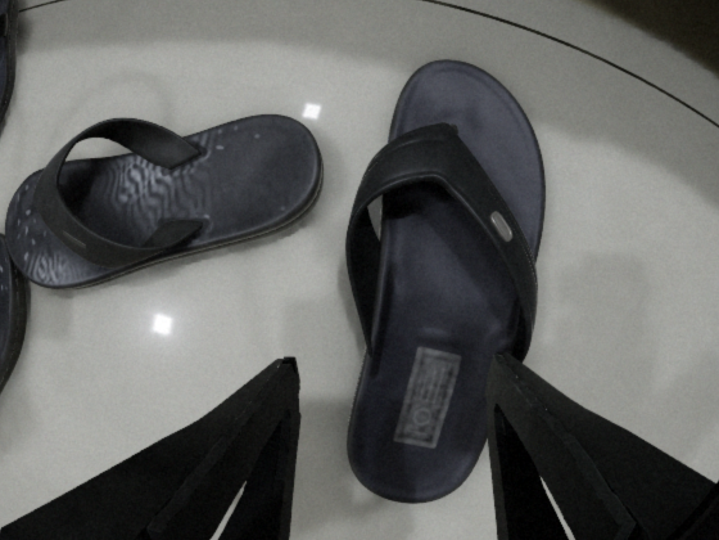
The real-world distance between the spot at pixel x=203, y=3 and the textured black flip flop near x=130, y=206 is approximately 19.1 centimetres.
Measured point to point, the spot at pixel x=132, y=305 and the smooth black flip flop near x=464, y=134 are 24.8 centimetres apart.
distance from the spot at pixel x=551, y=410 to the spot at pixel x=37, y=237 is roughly 33.0 centimetres
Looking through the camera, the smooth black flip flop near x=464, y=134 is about 22.9 centimetres away.
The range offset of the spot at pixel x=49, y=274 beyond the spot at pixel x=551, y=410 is 15.9 centimetres.
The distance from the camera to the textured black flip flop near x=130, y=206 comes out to 22.6 centimetres.
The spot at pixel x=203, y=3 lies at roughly 26.0 centimetres from the camera.
